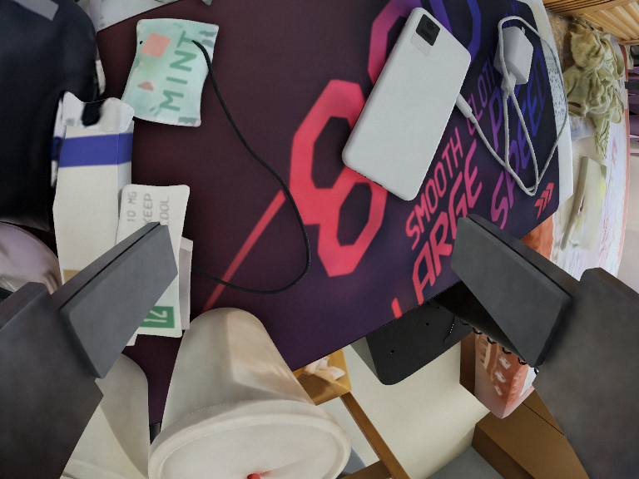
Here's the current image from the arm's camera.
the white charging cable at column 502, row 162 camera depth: 26.1 cm
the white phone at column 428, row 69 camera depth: 19.8 cm
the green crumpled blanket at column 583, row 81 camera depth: 53.7 cm
